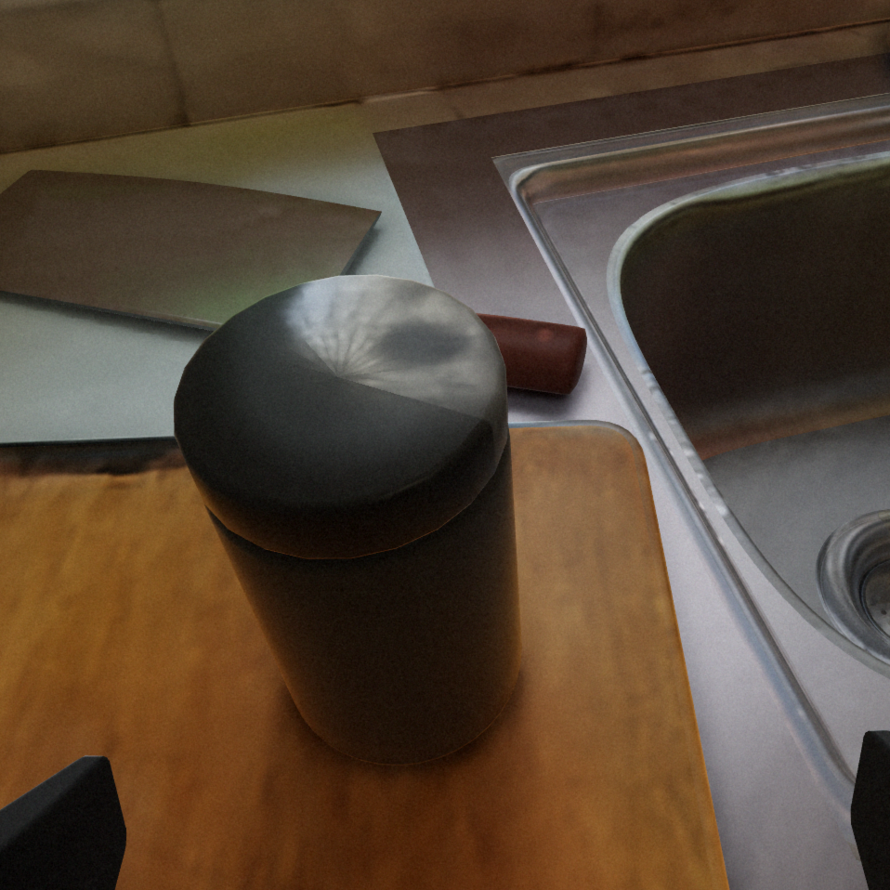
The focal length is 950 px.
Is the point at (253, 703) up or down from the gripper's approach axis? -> down
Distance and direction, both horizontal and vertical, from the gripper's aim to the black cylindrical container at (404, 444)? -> left 0.5 in, then up 0.8 in
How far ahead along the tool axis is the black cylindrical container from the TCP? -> 2.2 in
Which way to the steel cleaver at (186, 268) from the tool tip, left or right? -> left
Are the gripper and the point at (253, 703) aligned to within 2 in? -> no
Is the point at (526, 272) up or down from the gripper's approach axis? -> down
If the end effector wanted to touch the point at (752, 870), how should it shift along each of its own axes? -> right 2.6 in, then down 4.2 in, then forward 3.3 in
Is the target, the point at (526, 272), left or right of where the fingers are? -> right
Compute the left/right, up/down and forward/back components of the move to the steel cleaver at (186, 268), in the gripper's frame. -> left 5.1 in, then down 0.6 in, then forward 12.1 in
